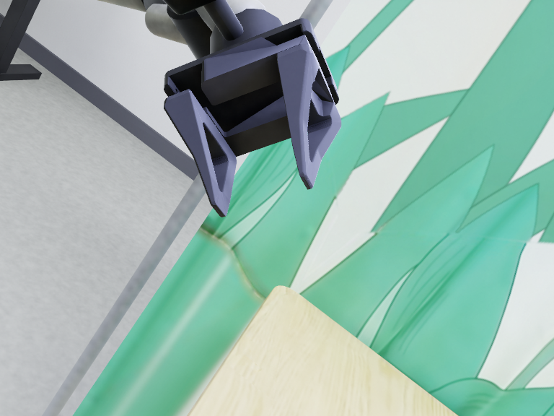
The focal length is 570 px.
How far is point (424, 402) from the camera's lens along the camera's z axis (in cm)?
65.8

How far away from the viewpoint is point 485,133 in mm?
591

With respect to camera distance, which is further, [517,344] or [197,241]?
[197,241]

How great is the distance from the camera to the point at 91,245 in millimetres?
1847

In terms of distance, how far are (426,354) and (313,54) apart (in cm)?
47.6

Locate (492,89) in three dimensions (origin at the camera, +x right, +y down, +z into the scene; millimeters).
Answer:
(218, -120, 582)

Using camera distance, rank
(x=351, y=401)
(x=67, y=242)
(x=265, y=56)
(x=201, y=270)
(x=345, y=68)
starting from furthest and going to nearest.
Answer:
(x=67, y=242)
(x=201, y=270)
(x=345, y=68)
(x=351, y=401)
(x=265, y=56)

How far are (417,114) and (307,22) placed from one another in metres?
0.298

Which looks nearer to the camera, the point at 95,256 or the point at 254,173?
the point at 254,173

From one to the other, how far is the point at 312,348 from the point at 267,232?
17.2cm

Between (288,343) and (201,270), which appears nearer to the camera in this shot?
(288,343)

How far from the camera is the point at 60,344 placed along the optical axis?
4.713ft

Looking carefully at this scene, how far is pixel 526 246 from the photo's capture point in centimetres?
62.4

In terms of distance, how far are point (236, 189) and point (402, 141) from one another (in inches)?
8.55

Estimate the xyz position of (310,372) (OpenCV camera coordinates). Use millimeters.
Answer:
(33, 163, 569)

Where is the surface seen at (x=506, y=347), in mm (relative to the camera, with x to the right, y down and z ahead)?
(266, 162, 666)

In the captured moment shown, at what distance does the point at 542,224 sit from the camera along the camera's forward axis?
61.2 centimetres

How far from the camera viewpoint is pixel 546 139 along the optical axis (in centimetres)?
57.9

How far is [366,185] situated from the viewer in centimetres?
65.6

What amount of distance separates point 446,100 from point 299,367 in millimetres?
314

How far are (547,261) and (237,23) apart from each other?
448 millimetres

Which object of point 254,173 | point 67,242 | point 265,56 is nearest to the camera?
point 265,56

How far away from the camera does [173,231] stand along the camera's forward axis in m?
0.784
